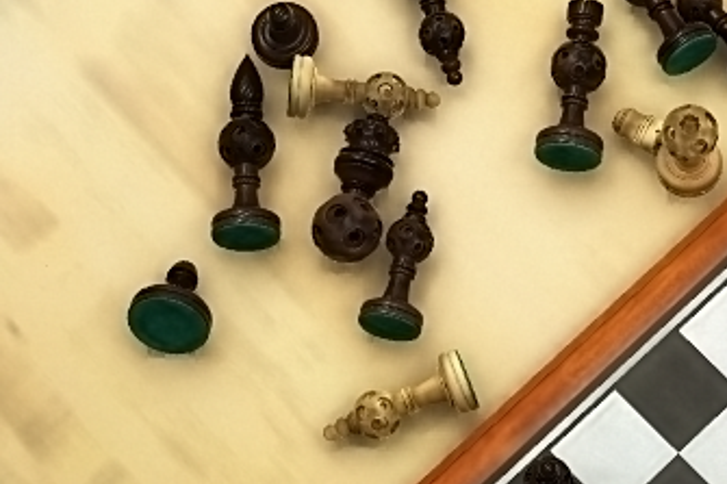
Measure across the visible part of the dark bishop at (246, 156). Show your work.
Real span ≈ 9.3 cm
Endpoints: (246, 54), (246, 251)
Span in the image = 251 - 54 = 197 px
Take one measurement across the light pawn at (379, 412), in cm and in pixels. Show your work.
Real span ≈ 7.0 cm
Endpoints: (323, 435), (468, 377)
Span in the image = sqrt((468 - 323)^2 + (435 - 377)^2) = 156 px
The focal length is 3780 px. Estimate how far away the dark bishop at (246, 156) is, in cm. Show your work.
Distance = focal length * real span / span in the image = 3780 * 9.3 / 197 = 178.4 cm
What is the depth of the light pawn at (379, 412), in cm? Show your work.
Distance = focal length * real span / span in the image = 3780 * 7.0 / 156 = 169.6 cm
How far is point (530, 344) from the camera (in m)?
1.70
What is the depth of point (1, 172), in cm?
173.5
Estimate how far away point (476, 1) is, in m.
1.76
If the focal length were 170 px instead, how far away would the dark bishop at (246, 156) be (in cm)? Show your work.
Distance = focal length * real span / span in the image = 170 * 9.3 / 197 = 8.0 cm
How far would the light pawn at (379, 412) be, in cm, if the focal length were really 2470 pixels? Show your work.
Distance = focal length * real span / span in the image = 2470 * 7.0 / 156 = 110.8 cm
